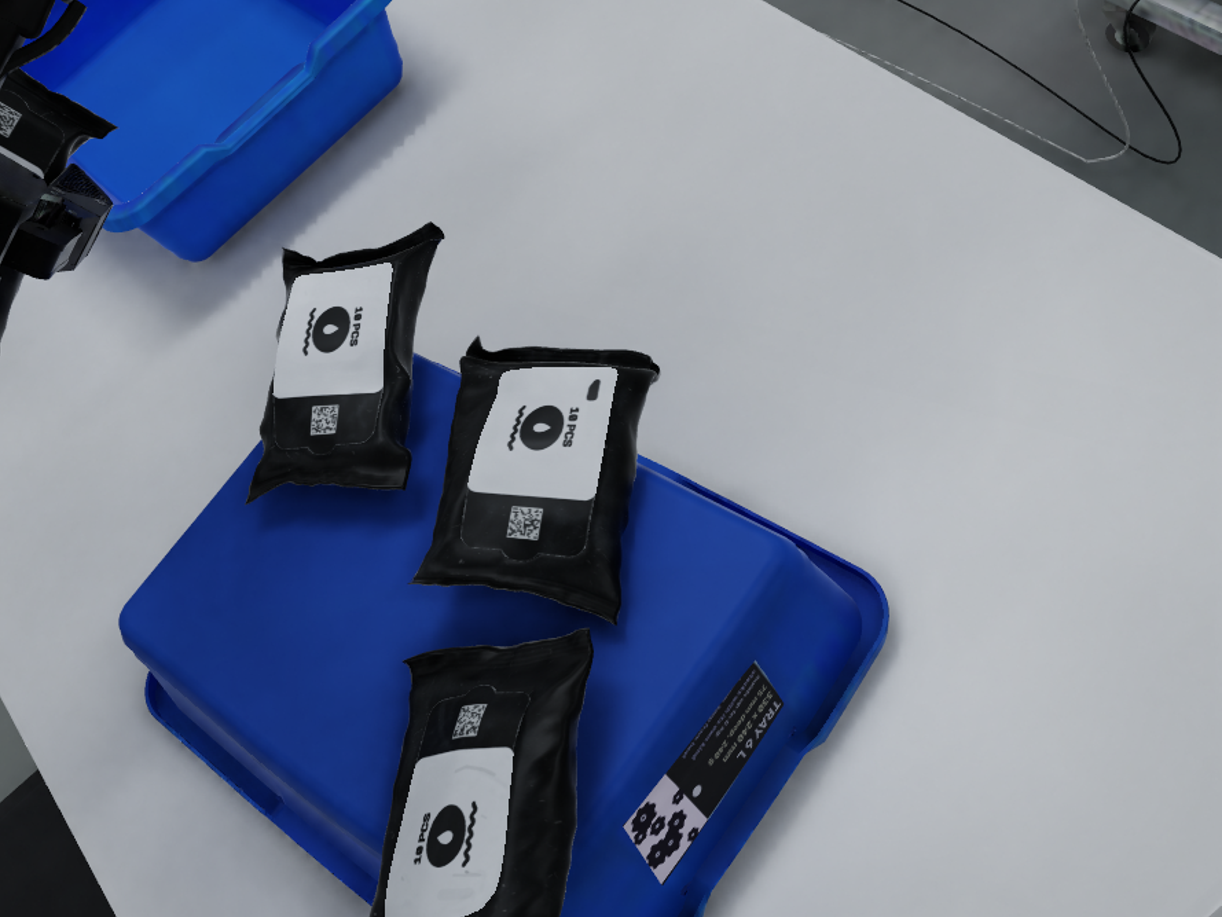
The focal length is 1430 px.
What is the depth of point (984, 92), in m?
1.753
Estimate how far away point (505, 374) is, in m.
0.622
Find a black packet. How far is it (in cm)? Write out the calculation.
Location: (539, 476)
Edges: (448, 452), (633, 489)
Size in pixels = √((633 - 448)² + (489 - 452)²) = 189 px
Real size ≈ 8.2 cm
Distance from the camera = focal length · real size / size in pixels = 1430 · 8.2 / 189 = 62.0 cm
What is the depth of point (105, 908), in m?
1.318
